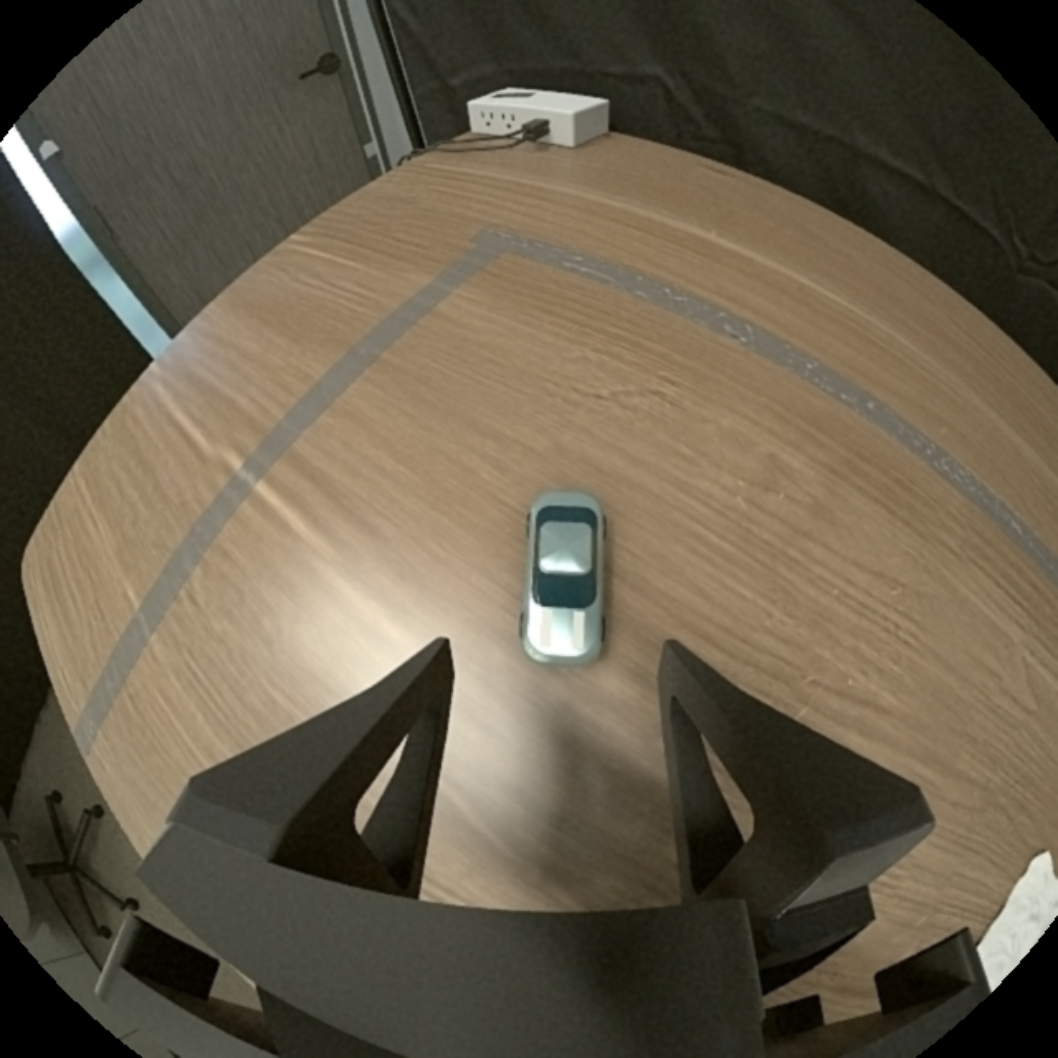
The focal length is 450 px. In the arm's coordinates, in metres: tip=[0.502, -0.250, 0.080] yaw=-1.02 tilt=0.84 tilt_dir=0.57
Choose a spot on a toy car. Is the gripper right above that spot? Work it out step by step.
Toy car: at (544, 624)
Spot straight below the gripper: (557, 672)
Error right in the image: about -0.005 m
Error up in the image: about 0.017 m
Image right, in the arm's axes = (cos(yaw), sin(yaw)) = (cos(-1.02), sin(-1.02)) = (0.523, -0.852)
Image up, in the arm's axes = (-sin(yaw), cos(yaw)) = (0.852, 0.523)
Move = error right * image right + error up * image up = -0.005 * (0.523, -0.852) + 0.017 * (0.852, 0.523) = (0.012, 0.013) m
New position = tip + move = (0.502, -0.250) + (0.012, 0.013) = (0.514, -0.237) m
Length of the move = sqrt(0.012^2 + 0.013^2) = 0.018 m
Lined up (within 0.02 m)? 0.018 < 0.02, so yes
